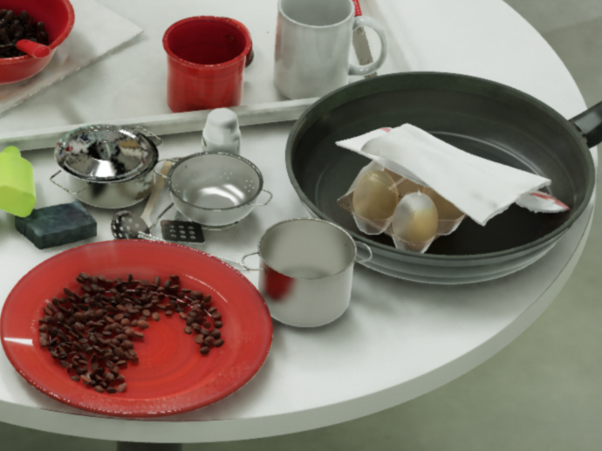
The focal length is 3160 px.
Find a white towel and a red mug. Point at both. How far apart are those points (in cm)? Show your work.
White towel: pixel (482, 182), depth: about 306.4 cm
Red mug: pixel (194, 67), depth: about 322.0 cm
Offset in the image plane: about 30.5 cm
Depth offset = 322.0 - 306.4 = 15.6 cm
Straight-line distance = sqrt(offset in the image plane^2 + depth offset^2) = sqrt(30.5^2 + 15.6^2) = 34.3 cm
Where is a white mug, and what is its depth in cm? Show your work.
Pixel: (304, 54)
Opposite edges: (275, 40), (388, 47)
Size in pixels = sqrt((388 - 275)^2 + (47 - 40)^2) = 113 px
Actual size: about 12.0 cm
Depth = focal length * actual size / size in pixels = 3160 * 12.0 / 113 = 335.6 cm
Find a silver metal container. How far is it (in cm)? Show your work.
Pixel: (300, 297)
Opposite edges: (259, 239), (348, 301)
Size in pixels = sqrt((348 - 259)^2 + (301 - 239)^2) = 108 px
Actual size: about 10.5 cm
Depth = focal length * actual size / size in pixels = 3160 * 10.5 / 108 = 307.2 cm
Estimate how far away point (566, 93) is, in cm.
335.2
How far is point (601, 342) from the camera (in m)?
4.17
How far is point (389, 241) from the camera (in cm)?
313.6
